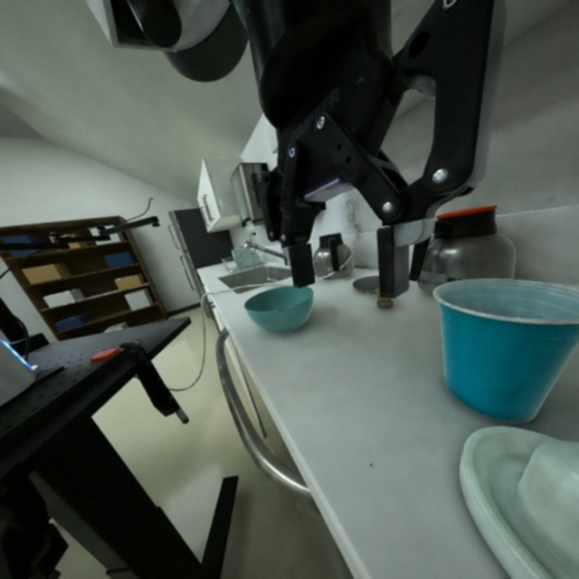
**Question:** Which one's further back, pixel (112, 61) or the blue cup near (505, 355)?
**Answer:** Pixel (112, 61)

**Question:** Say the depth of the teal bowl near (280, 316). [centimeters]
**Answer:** 34.9 cm

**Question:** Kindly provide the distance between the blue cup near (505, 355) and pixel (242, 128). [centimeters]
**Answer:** 171.0 cm

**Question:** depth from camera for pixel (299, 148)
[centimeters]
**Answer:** 10.6 cm

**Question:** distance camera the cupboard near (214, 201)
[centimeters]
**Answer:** 151.5 cm

